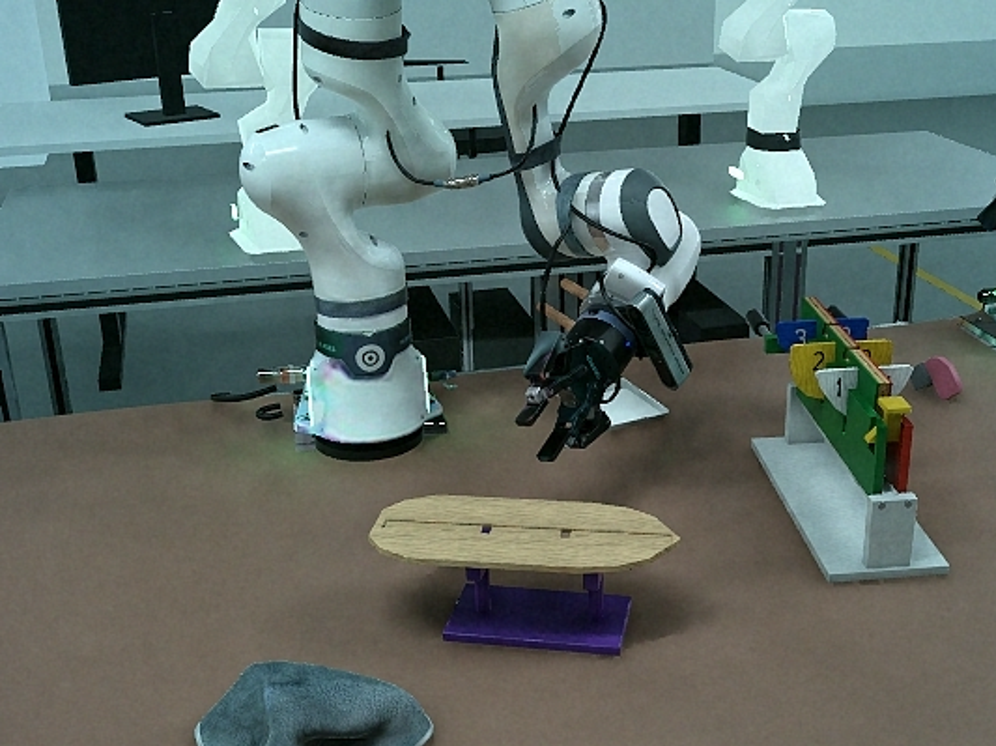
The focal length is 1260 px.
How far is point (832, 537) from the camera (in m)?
1.36
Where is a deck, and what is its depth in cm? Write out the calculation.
Pixel: (421, 543)
Edge pixels: (374, 527), (679, 543)
Apparent size = √((679 − 374)² + (543 − 527)²) = 305 px
True size ≈ 29.2 cm
Depth = focal length × true size ÷ apparent size = 1260 × 29.2 ÷ 305 = 120.6 cm
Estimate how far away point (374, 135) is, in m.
1.44
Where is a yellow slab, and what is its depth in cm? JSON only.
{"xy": [802, 361], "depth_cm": 142.0}
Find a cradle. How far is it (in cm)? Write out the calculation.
Pixel: (488, 612)
Edge pixels: (457, 601), (627, 615)
Apparent size = √((627 − 457)² + (615 − 601)²) = 171 px
True size ≈ 16.9 cm
Depth = focal length × true size ÷ apparent size = 1260 × 16.9 ÷ 171 = 124.5 cm
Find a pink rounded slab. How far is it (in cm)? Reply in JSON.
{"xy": [944, 382], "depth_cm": 173.1}
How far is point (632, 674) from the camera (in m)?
1.16
